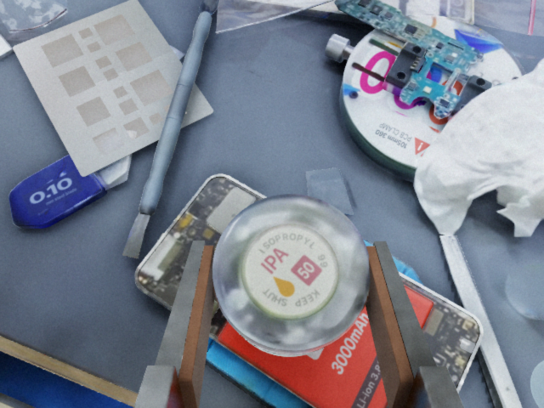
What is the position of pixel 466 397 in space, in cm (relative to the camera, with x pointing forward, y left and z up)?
(19.9, -9.1, -9.0)

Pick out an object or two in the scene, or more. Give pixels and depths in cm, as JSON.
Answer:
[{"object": "long metal tweezers", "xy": [497, 365], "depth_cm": 19.7}, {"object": "blue screen opener", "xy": [41, 210], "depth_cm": 22.5}, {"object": "solder stencil sheet", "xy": [108, 53], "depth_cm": 26.1}, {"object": "teal circuit board", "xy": [387, 23], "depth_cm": 24.8}]

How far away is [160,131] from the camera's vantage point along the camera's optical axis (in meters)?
0.244

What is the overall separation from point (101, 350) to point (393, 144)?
180 mm

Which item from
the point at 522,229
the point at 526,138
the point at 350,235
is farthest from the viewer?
the point at 522,229

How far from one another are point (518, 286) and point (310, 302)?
149mm

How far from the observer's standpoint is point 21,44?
0.262 metres

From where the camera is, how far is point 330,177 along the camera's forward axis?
0.236 m

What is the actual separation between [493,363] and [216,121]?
19.0 centimetres

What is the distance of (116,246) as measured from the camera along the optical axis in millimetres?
224

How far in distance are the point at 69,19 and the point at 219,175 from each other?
6.26 inches

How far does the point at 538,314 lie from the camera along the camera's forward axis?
212 millimetres

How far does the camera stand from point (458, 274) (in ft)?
0.702

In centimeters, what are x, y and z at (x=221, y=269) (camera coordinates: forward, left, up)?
(12.7, 1.5, -2.0)

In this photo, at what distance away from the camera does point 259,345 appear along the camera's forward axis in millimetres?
122

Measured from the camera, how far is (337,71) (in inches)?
10.34

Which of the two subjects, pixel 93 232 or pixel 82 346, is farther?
pixel 93 232

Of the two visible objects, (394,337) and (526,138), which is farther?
(526,138)
